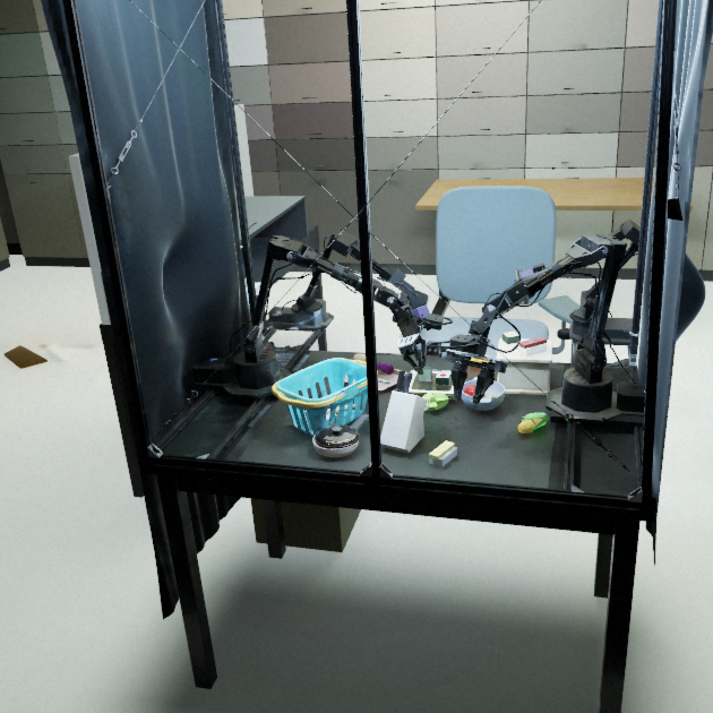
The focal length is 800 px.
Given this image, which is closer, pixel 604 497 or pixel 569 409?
pixel 604 497

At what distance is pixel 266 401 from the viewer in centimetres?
229.6

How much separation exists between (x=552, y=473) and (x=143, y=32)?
144.3 centimetres

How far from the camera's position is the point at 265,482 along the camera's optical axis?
6.345 ft

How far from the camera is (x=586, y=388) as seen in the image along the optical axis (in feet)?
6.665

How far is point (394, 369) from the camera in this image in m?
2.418

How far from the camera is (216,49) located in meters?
2.372

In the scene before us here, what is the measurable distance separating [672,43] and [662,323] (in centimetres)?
57.2

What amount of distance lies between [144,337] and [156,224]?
29.1cm

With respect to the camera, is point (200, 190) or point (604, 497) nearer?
point (604, 497)

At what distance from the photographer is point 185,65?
215.5cm

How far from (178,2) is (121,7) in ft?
0.932

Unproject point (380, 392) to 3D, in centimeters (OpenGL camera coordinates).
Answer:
(7.1, -10.3, -231.0)

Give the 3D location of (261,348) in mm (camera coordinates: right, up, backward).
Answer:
(-278, 25, -2341)

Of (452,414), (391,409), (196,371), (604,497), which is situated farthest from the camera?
(196,371)

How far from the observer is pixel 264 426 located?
2.160 m

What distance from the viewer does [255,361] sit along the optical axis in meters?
2.279
